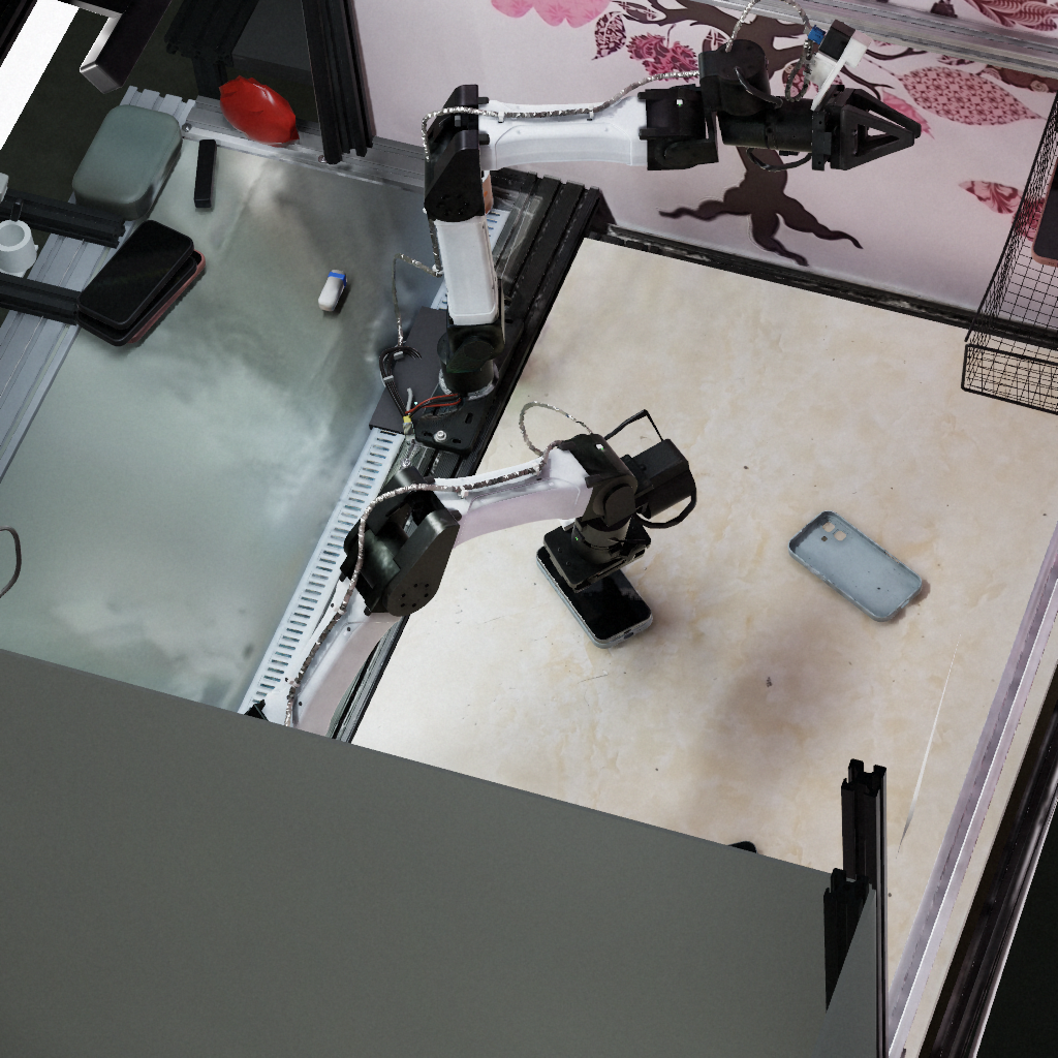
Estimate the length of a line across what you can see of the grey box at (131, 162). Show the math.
True size ≈ 10.0 cm
Endpoints: (92, 142), (165, 180)
Size in pixels = √((165 − 92)² + (180 − 142)²) = 82 px
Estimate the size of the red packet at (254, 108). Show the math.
True size ≈ 10.9 cm
Endpoints: (224, 84), (294, 141)
Size in pixels = √((294 − 224)² + (141 − 84)²) = 90 px
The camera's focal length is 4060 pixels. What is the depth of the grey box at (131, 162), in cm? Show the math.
Distance = focal length × true size ÷ size in pixels = 4060 × 10.0 ÷ 82 = 495.1 cm
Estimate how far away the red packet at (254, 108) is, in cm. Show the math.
Distance = focal length × true size ÷ size in pixels = 4060 × 10.9 ÷ 90 = 491.7 cm
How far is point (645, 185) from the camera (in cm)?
482.8
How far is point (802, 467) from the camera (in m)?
4.606
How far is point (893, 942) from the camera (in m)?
4.246
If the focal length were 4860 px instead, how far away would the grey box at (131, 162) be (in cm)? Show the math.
Distance = focal length × true size ÷ size in pixels = 4860 × 10.0 ÷ 82 = 592.7 cm
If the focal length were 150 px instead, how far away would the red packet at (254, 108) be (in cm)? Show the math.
Distance = focal length × true size ÷ size in pixels = 150 × 10.9 ÷ 90 = 18.2 cm
